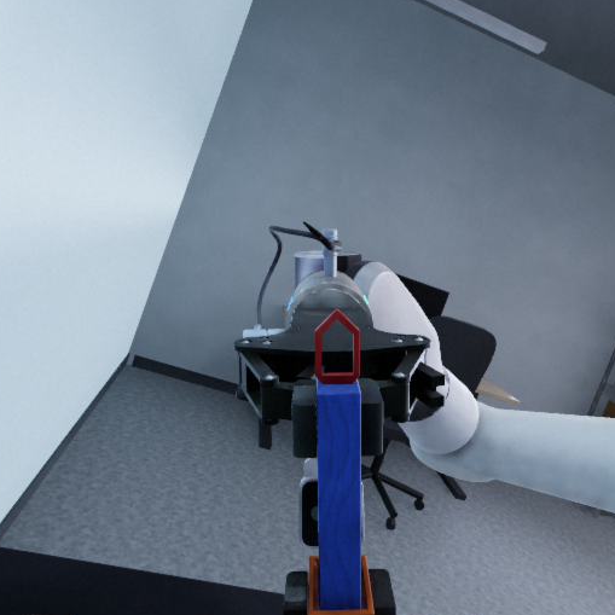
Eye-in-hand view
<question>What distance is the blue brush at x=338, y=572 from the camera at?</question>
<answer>15.9 cm</answer>
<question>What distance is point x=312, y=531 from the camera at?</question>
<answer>30.8 cm</answer>
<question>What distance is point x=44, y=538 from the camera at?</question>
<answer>167.5 cm</answer>
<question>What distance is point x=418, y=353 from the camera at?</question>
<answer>20.6 cm</answer>
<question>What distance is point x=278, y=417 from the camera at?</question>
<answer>17.9 cm</answer>
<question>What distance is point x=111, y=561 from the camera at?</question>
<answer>167.2 cm</answer>
